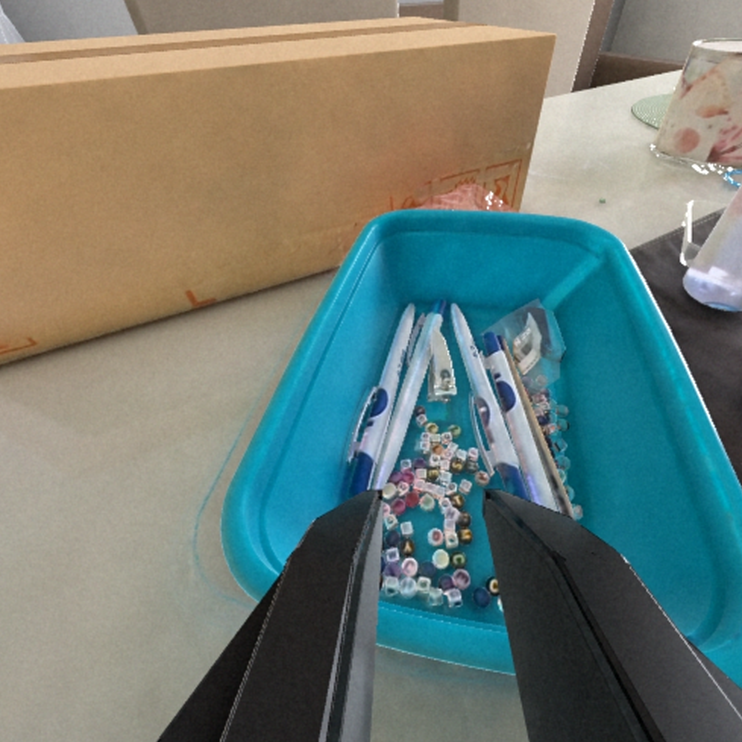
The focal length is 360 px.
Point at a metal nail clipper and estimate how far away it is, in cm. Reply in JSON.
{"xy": [439, 380], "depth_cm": 20.0}
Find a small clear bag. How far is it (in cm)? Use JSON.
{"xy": [536, 366], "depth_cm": 21.0}
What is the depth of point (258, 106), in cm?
21.8
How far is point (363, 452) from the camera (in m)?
0.172
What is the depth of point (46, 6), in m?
1.098
